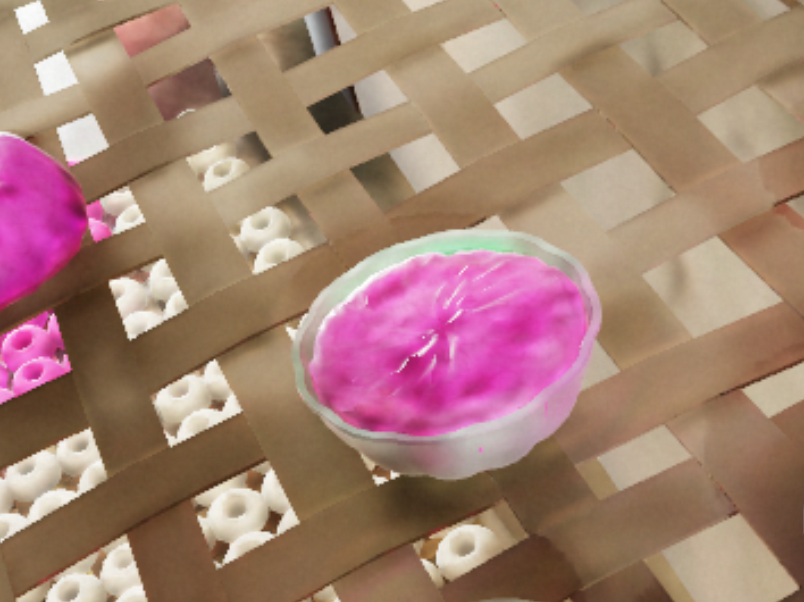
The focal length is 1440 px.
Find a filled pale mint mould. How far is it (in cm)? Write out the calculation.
Pixel: (514, 435)
Opposite edges: (302, 397), (601, 312)
Size in the image = √((601 − 302)² + (397 − 312)²) = 311 px
Real size ≈ 6.3 cm
Distance from the camera = focal length × real size / size in the image = 1440 × 6.3 / 311 = 29.2 cm
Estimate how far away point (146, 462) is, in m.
0.33
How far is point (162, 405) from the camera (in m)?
1.36
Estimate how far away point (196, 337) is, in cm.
35.3
